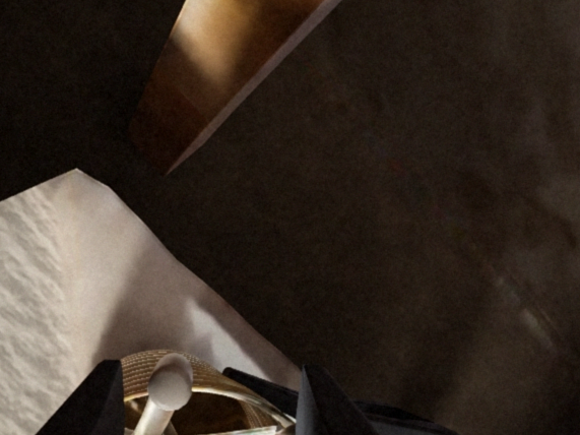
Query: does the spot at x=168, y=387 exceed 80 mm in distance from the camera
(yes/no)
Result: Yes
Query: Based on this photo, what's the distance between the spot at x=223, y=98 and the curved metal rod near x=176, y=393?
Result: 296 mm
Query: Guess how far the spot at x=223, y=98 is from the lens.
Result: 391 mm
Query: So how far away from us is the curved metal rod near x=176, y=393 in this picture?
Result: 112 mm
Query: What depth does the camera see the spot at x=204, y=24 at?
Result: 347 mm
Query: Estimate the camera's range to the spot at x=270, y=421.
Result: 226 mm
